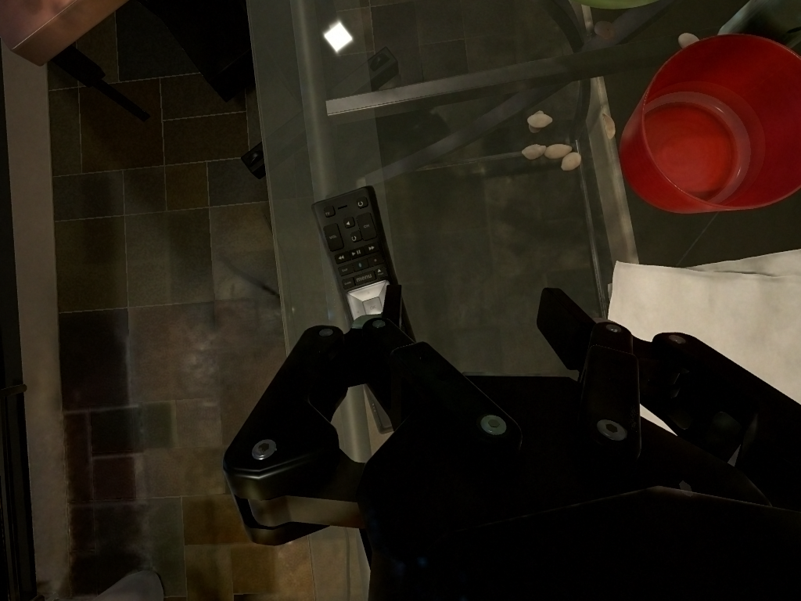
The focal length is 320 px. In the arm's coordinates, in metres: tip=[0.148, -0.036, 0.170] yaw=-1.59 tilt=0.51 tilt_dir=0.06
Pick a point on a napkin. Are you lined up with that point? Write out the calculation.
Napkin: at (784, 268)
Spot straight below the gripper: (449, 303)
Error right in the image ≈ 0.257 m
Error up in the image ≈ 0.032 m
Image right, in the arm's axes = (cos(yaw), sin(yaw)) = (cos(-1.59), sin(-1.59)) = (-0.019, -1.000)
Image up, in the arm's axes = (-sin(yaw), cos(yaw)) = (1.000, -0.019)
Move = error right × image right + error up × image up = 0.257 × (-0.019, -1.000) + 0.032 × (1.000, -0.019) = (0.027, -0.258) m
Goal = tip + move = (0.148, -0.036) + (0.027, -0.258) = (0.175, -0.294) m
Distance to move = √(0.027² + (-0.258)²) = 0.259 m
Lined up (within 0.02 m)? 0.259 ≥ 0.02, so no
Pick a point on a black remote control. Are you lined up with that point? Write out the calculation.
Black remote control: at (352, 230)
Spot straight below the gripper: (449, 303)
Error right in the image ≈ -0.078 m
Error up in the image ≈ 0.054 m
Image right, in the arm's axes = (cos(yaw), sin(yaw)) = (cos(-1.59), sin(-1.59)) = (-0.019, -1.000)
Image up, in the arm's axes = (-sin(yaw), cos(yaw)) = (1.000, -0.019)
Move = error right × image right + error up × image up = -0.078 × (-0.019, -1.000) + 0.054 × (1.000, -0.019) = (0.055, 0.077) m
Goal = tip + move = (0.148, -0.036) + (0.055, 0.077) = (0.203, 0.041) m
Distance to move = √(0.055² + 0.077²) = 0.095 m
Lined up (within 0.02 m)? 0.095 ≥ 0.02, so no
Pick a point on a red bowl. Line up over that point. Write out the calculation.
Red bowl: at (747, 147)
Spot straight below the gripper: (449, 303)
Error right in the image ≈ 0.229 m
Error up in the image ≈ 0.126 m
Image right, in the arm's axes = (cos(yaw), sin(yaw)) = (cos(-1.59), sin(-1.59)) = (-0.019, -1.000)
Image up, in the arm's axes = (-sin(yaw), cos(yaw)) = (1.000, -0.019)
Move = error right × image right + error up × image up = 0.229 × (-0.019, -1.000) + 0.126 × (1.000, -0.019) = (0.122, -0.231) m
Goal = tip + move = (0.148, -0.036) + (0.122, -0.231) = (0.270, -0.267) m
Distance to move = √(0.122² + (-0.231)²) = 0.261 m
Lined up already (within 0.02 m)? 0.261 ≥ 0.02, so no
